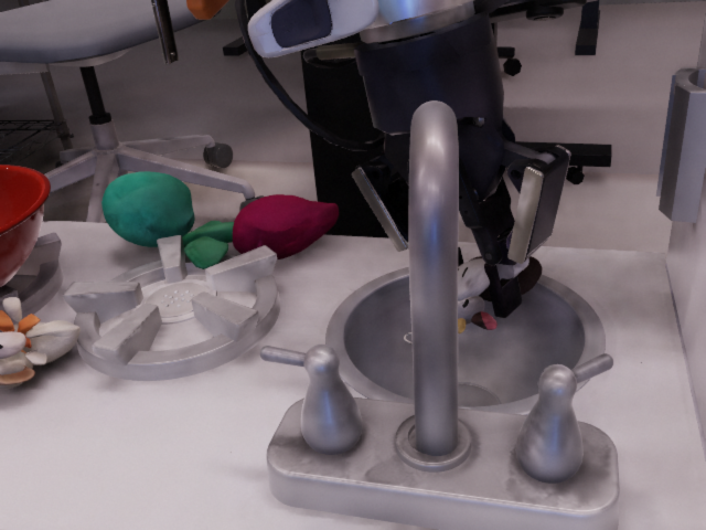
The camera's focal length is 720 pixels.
Input: Estimate the distance between the camera and the toy tap knob at pixel [556, 455]. I need it in millimetres.
Output: approximately 296 mm
Input: Judging from the image, how far is the toy tap spout at pixel [435, 435] from the magenta plush toy at pixel [274, 223], in millimetres?
Output: approximately 238 mm
Input: Depth-wise, which is further back, the spot at [355, 377] or the toy tap spout at pixel [435, 435]?
Output: the spot at [355, 377]
Input: The magenta plush toy at pixel [274, 223] is it farther from camera than the spot at [597, 340]?
Output: yes
Input: Which is nearer to us in this shot, the spot at [515, 325] or the spot at [354, 19]?
Output: the spot at [354, 19]
Input: Need the farther of the spot at [671, 303] and the spot at [351, 84] from the camera.
Output: the spot at [351, 84]
Input: How far away from the viewer does the spot at [579, 226] sit, in millimetres?
Output: approximately 1452 mm
